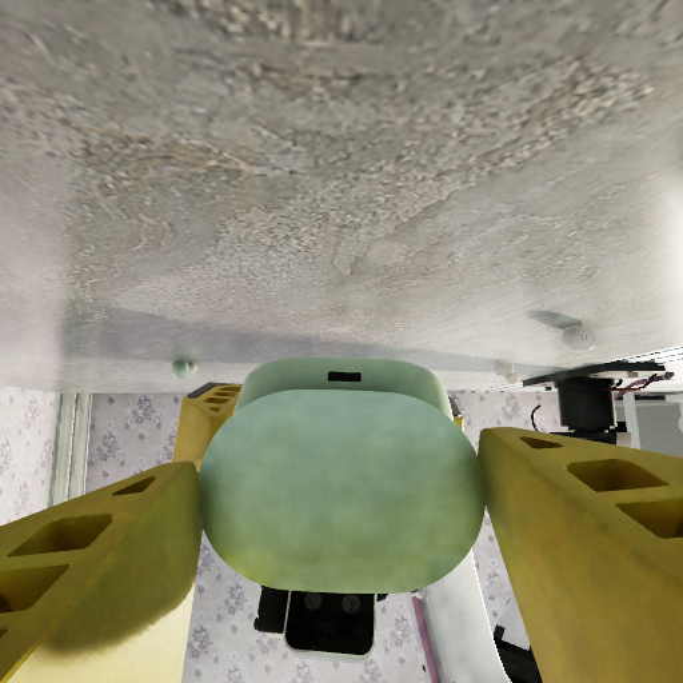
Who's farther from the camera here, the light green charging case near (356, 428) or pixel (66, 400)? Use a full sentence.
As for the light green charging case near (356, 428) and pixel (66, 400), the farther away is pixel (66, 400).

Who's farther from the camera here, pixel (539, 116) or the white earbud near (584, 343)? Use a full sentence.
As for pixel (539, 116) and the white earbud near (584, 343), the farther away is the white earbud near (584, 343).

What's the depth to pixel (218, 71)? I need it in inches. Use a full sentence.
Relative to the camera, pixel (218, 71) sits at a depth of 3.2 in.

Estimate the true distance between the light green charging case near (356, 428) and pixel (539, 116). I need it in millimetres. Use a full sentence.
Between the light green charging case near (356, 428) and pixel (539, 116), the distance is 75 mm.

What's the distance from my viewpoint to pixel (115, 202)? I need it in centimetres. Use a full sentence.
Relative to the camera, pixel (115, 202) sits at a depth of 12.8 cm.

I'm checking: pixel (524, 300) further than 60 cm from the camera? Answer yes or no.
No.

